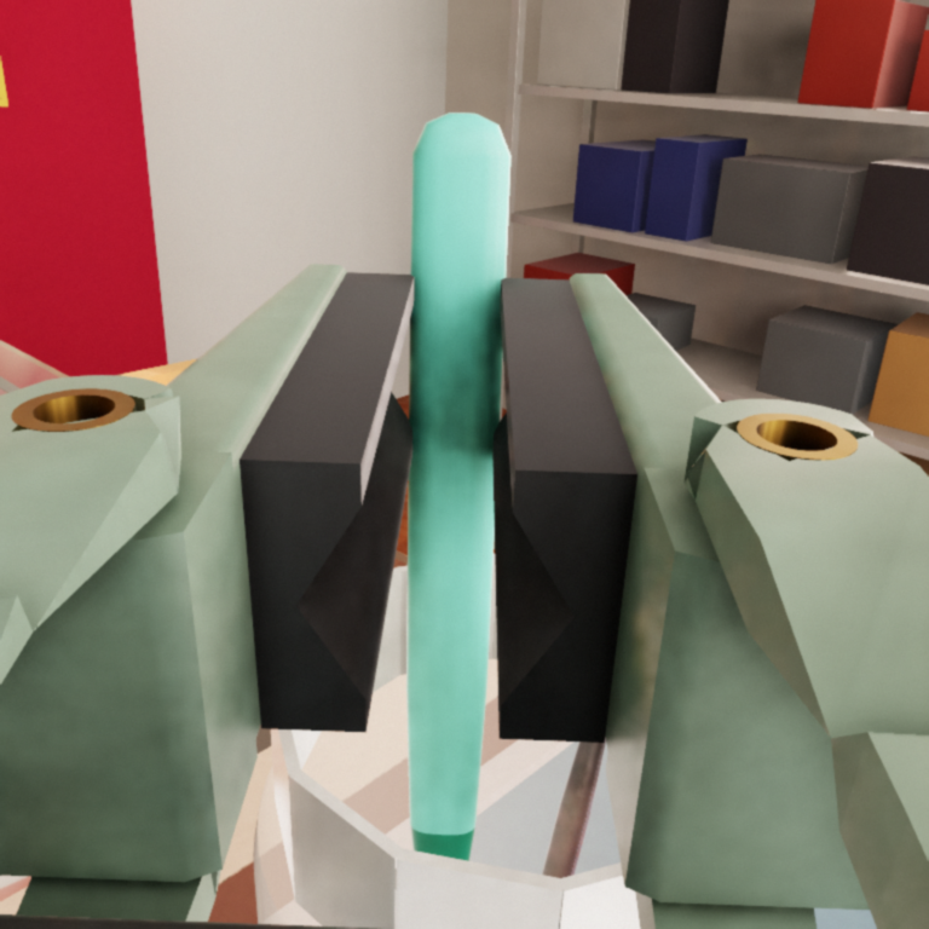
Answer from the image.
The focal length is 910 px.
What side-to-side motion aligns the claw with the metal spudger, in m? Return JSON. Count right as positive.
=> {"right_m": 0.018}
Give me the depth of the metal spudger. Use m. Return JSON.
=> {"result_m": 0.140}
